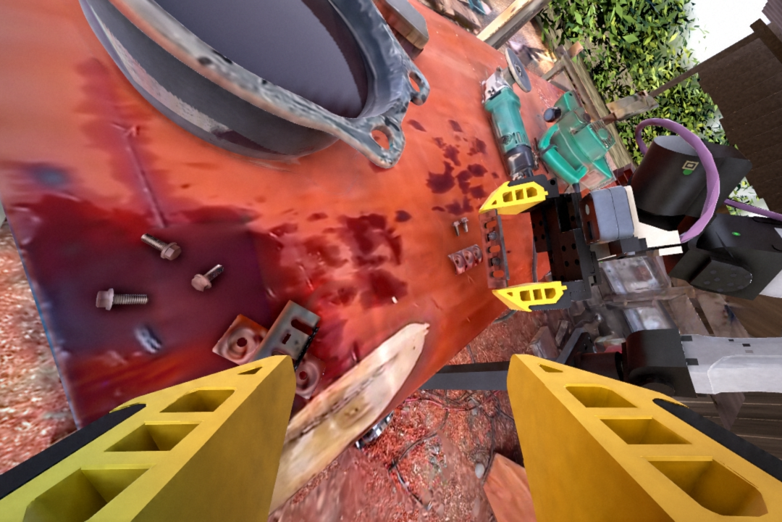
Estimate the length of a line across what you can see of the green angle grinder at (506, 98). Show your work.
Physical span ≈ 26.3 cm
Edges: (505, 48), (510, 176)
Span in the image = √((510 − 505)² + (176 − 48)²) = 128 px
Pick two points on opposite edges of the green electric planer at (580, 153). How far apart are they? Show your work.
Physical span ≈ 26.9 cm
Edges: (544, 111), (607, 184)
Span in the image = √((607 − 544)² + (184 − 111)²) = 96 px
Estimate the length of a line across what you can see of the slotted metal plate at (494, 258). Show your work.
Physical span ≈ 8.1 cm
Edges: (488, 211), (499, 287)
Span in the image = √((499 − 488)² + (287 − 211)²) = 77 px
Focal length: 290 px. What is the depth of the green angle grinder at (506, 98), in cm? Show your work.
Distance from the camera = focal length × physical span ÷ span in the image = 290 × 26.3 ÷ 128 = 59.6 cm
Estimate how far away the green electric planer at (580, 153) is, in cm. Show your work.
Distance from the camera = focal length × physical span ÷ span in the image = 290 × 26.9 ÷ 96 = 81.3 cm
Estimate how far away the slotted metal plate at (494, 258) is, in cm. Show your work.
Distance from the camera = focal length × physical span ÷ span in the image = 290 × 8.1 ÷ 77 = 30.5 cm
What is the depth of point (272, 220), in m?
0.252
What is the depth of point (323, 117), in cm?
18.3
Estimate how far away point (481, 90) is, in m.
0.678
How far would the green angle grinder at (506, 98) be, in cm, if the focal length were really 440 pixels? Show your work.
Distance from the camera = focal length × physical span ÷ span in the image = 440 × 26.3 ÷ 128 = 90.4 cm
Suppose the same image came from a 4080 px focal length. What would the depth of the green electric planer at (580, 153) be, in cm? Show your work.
Distance from the camera = focal length × physical span ÷ span in the image = 4080 × 26.9 ÷ 96 = 1143.2 cm
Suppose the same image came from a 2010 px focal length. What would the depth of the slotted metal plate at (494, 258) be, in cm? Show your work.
Distance from the camera = focal length × physical span ÷ span in the image = 2010 × 8.1 ÷ 77 = 211.4 cm
